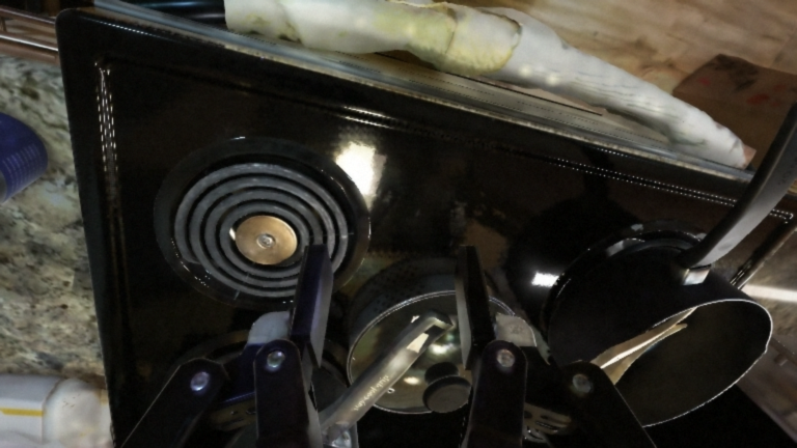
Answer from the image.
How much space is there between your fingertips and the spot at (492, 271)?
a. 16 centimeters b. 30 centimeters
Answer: b
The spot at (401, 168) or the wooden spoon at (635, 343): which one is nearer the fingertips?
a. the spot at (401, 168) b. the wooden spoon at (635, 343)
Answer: a
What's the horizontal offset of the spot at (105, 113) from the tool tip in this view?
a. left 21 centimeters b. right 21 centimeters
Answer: a
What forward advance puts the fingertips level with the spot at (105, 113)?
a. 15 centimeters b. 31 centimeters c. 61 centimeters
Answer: a
